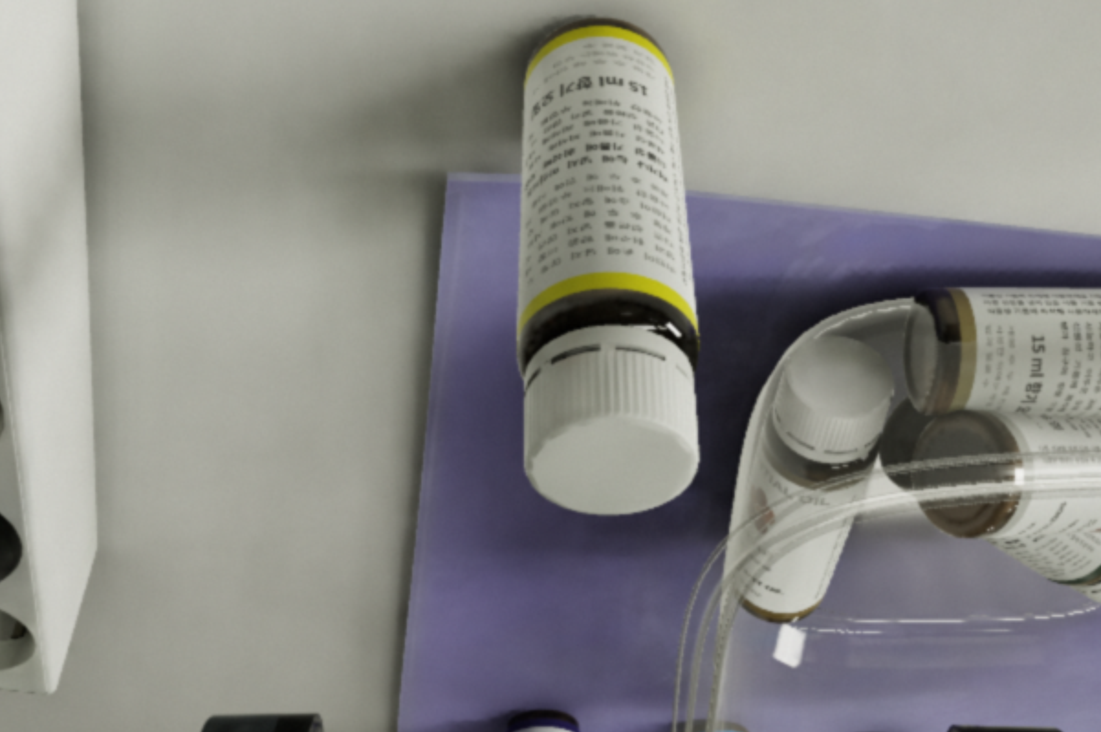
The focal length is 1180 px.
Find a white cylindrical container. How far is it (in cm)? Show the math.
Pixel: (572, 231)
Endpoints: (520, 198), (684, 196)
Size in pixels = sqrt((684 - 520)^2 + (198 - 196)^2) = 164 px
True size ≈ 2.3 cm
Depth = focal length * true size / size in pixels = 1180 * 2.3 / 164 = 16.5 cm
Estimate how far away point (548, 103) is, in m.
0.172
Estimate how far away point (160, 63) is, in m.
0.188
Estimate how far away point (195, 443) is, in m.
0.267
